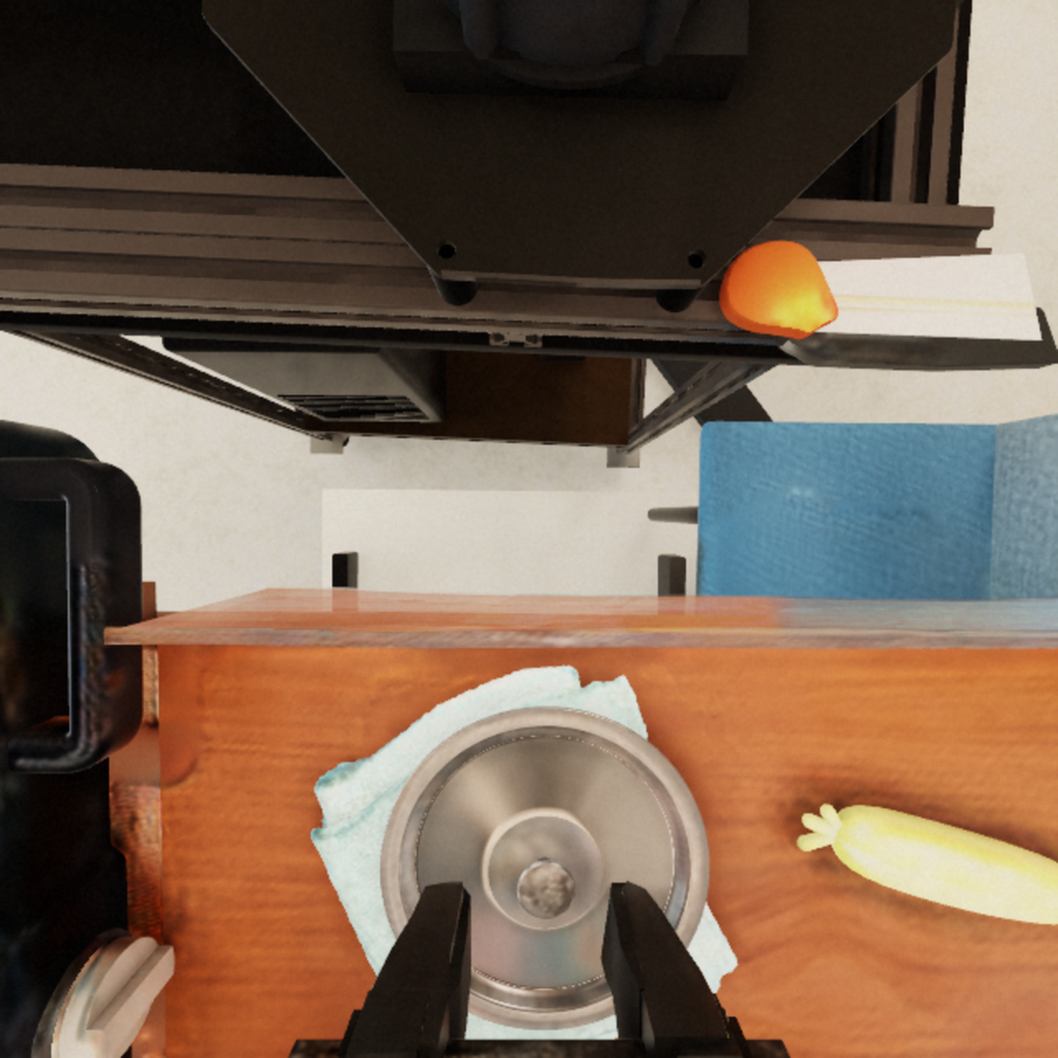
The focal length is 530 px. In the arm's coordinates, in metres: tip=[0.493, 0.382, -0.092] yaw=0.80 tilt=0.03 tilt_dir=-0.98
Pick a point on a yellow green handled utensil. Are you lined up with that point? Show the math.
Yellow green handled utensil: pixel (867, 837)
Where the gripper would land: (539, 905)
Offset right in the picture ≈ 0.095 m
Offset up in the picture ≈ 0.018 m
Picture right, in the arm's axes = (cos(yaw), sin(yaw)) = (cos(0.80), sin(0.80)) = (0.697, 0.717)
Picture up, in the arm's axes = (-sin(yaw), cos(yaw)) = (-0.717, 0.697)
Move = offset right × picture right + offset up × picture up = 0.095 × (0.697, 0.717) + 0.018 × (-0.717, 0.697) = (0.053, 0.081) m
Goal = tip + move = (0.493, 0.382) + (0.053, 0.081) = (0.546, 0.463) m
Distance to move = √(0.053² + 0.081²) = 0.097 m
Lined up (within 0.02 m)? 0.097 ≥ 0.02, so no
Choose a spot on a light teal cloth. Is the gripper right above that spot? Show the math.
Light teal cloth: pixel (346, 787)
Where the gripper would land: (539, 905)
Offset right in the picture ≈ -0.060 m
Offset up in the picture ≈ 0.025 m
Picture right, in the arm's axes = (cos(yaw), sin(yaw)) = (cos(0.80), sin(0.80)) = (0.697, 0.717)
Picture up, in the arm's axes = (-sin(yaw), cos(yaw)) = (-0.717, 0.697)
Move = offset right × picture right + offset up × picture up = -0.060 × (0.697, 0.717) + 0.025 × (-0.717, 0.697) = (-0.060, -0.026) m
Goal = tip + move = (0.493, 0.382) + (-0.060, -0.026) = (0.433, 0.356) m
Distance to move = √((-0.060)² + (-0.026)²) = 0.065 m
Lined up (within 0.02 m)? 0.065 ≥ 0.02, so no
